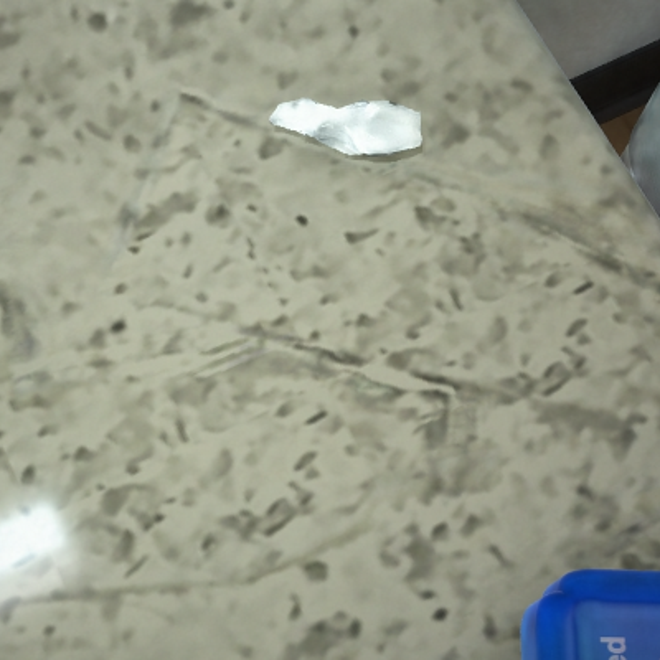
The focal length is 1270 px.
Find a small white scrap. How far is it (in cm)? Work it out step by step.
Location: (385, 122)
Opposite edges: (270, 122), (420, 131)
Size in pixels = √((420 − 270)² + (131 − 122)²) = 150 px
True size ≈ 2.6 cm
Distance = focal length × true size / size in pixels = 1270 × 2.6 / 150 = 22.0 cm
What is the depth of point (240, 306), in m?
0.208
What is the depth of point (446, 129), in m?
0.220
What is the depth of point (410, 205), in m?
0.215
